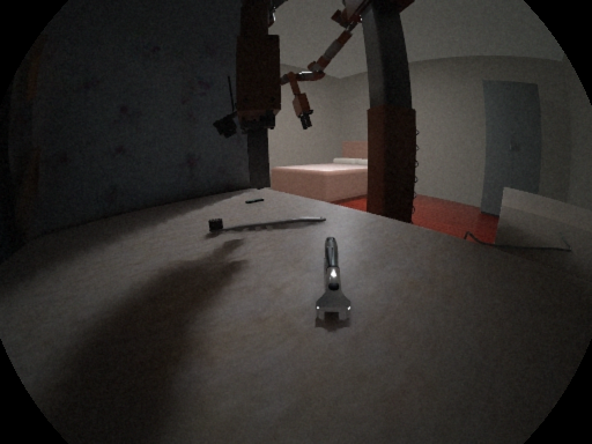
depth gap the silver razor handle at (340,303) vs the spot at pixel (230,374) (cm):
4.2
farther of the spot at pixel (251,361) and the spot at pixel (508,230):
spot at pixel (508,230)
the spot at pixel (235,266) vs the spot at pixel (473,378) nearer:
spot at pixel (473,378)
